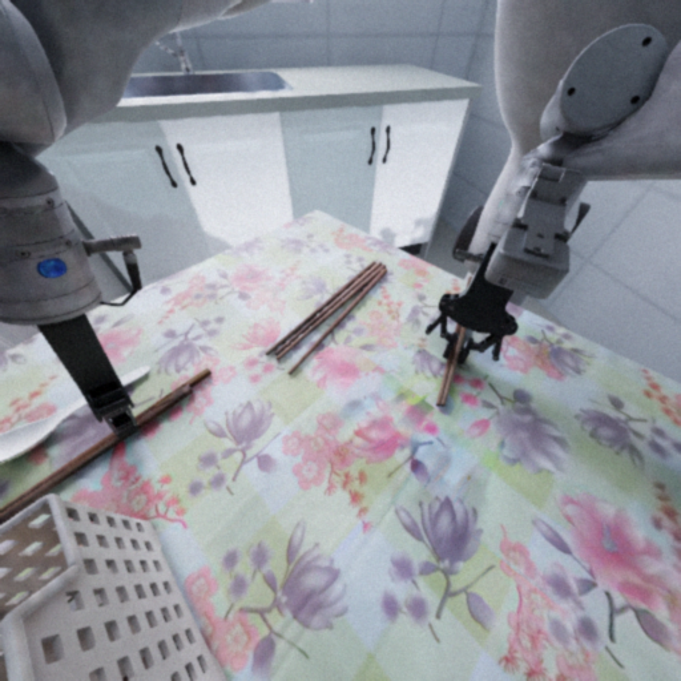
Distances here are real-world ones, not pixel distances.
Prompt: How far is the point at (515, 140) to the point at (325, 478)?
Response: 478 mm

Prompt: Is the distance from the camera to the brown chopstick seen at (59, 480) greater than the distance to the point at (655, 248)?
Response: no

Prompt: For this image, determine the depth of the point at (325, 478).
Response: 267 mm

Prompt: The point at (664, 418) — depth?
Response: 312 mm

Prompt: Is the camera closer to the point at (162, 604) than to the white spoon seen at (11, 446)?
Response: yes

Prompt: Next: the point at (516, 55) or the point at (20, 61), which is closer to the camera?
Response: the point at (20, 61)

Prompt: In this photo, does the point at (515, 140) lie less than 300 mm from the point the shot was taken from?
Response: no

